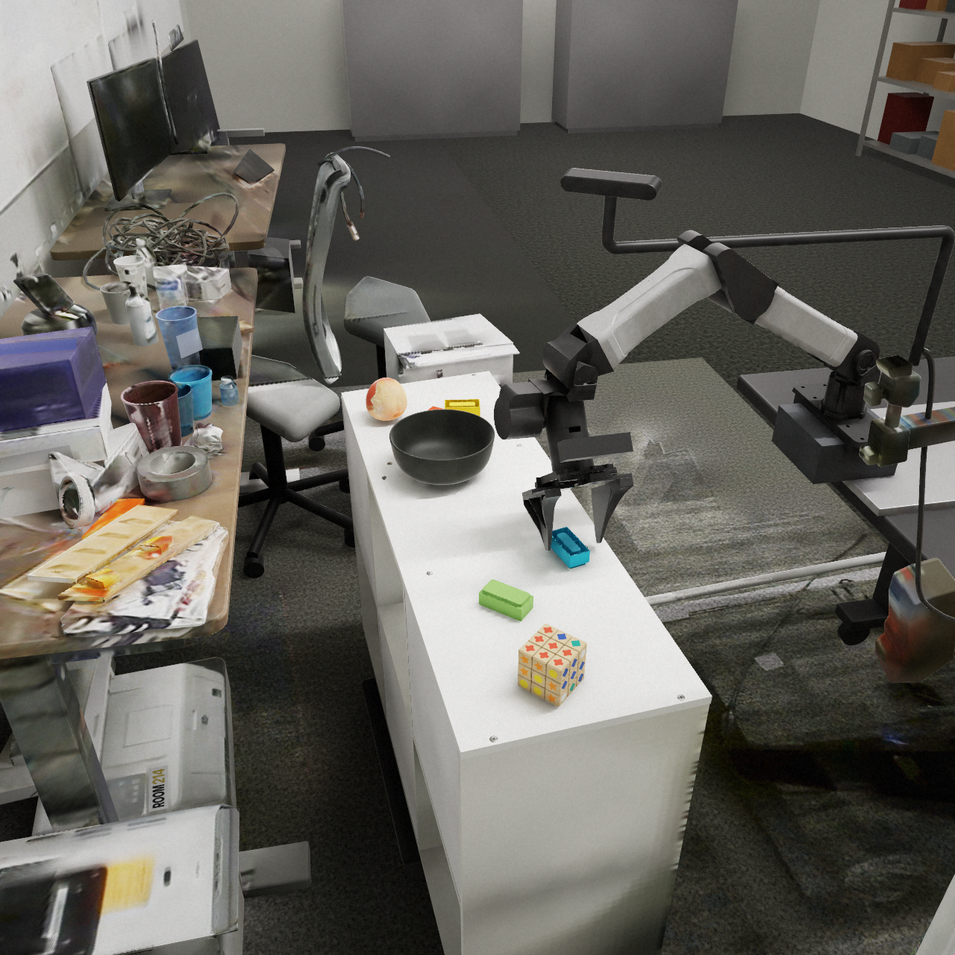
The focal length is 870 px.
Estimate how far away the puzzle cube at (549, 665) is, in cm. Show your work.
Physical size ≈ 7.8 cm
Edges: (535, 695), (566, 633)
Apparent size = √((566 - 535)² + (695 - 633)²) = 69 px
Depth = focal length × physical size / apparent size = 870 × 7.8 / 69 = 98.3 cm
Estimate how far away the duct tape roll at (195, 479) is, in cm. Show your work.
Physical size ≈ 11.6 cm
Edges: (139, 482), (209, 464)
Apparent size = √((209 - 139)² + (482 - 464)²) = 72 px
Depth = focal length × physical size / apparent size = 870 × 11.6 / 72 = 140.2 cm
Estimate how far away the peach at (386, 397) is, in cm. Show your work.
Physical size ≈ 7.5 cm
Edges: (386, 377), (386, 420)
Apparent size = 420 - 377 = 43 px
Depth = focal length × physical size / apparent size = 870 × 7.5 / 43 = 151.7 cm
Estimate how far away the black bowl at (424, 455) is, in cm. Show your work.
Physical size ≈ 15.8 cm
Edges: (390, 446), (493, 446)
Apparent size = 493 - 390 = 103 px
Depth = focal length × physical size / apparent size = 870 × 15.8 / 103 = 133.5 cm
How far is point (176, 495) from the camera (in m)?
1.460
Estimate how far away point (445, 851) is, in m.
1.154
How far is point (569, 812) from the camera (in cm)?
103.6
